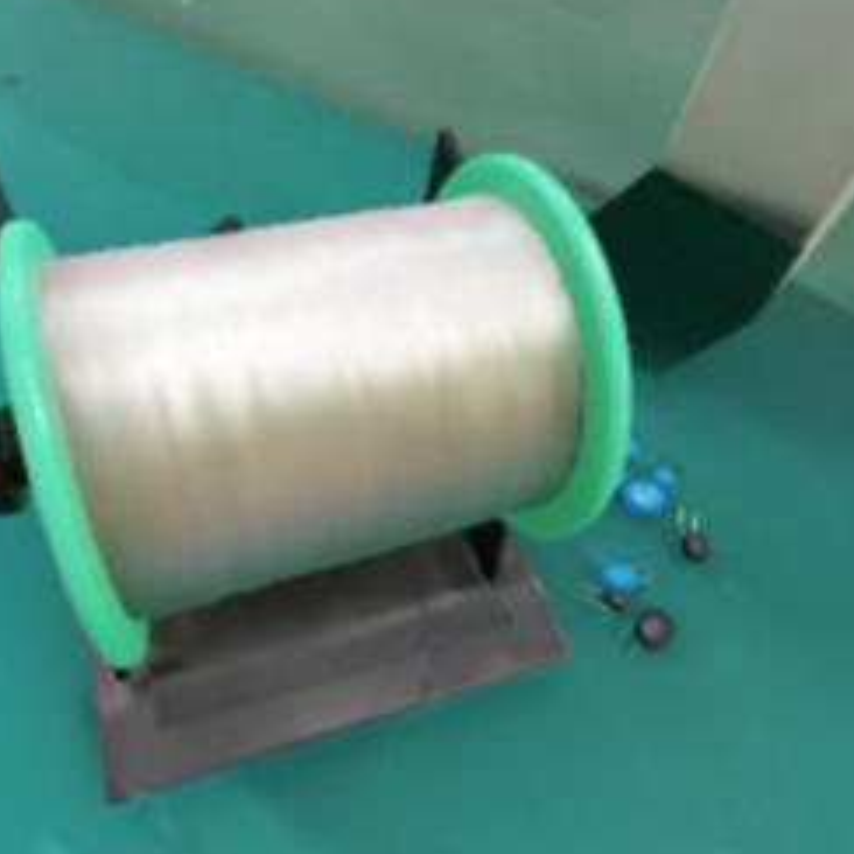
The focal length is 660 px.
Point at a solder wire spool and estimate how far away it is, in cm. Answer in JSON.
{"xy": [134, 442], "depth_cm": 6.9}
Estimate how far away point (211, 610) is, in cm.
13.7
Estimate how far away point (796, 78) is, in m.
0.12
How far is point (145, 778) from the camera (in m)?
0.12
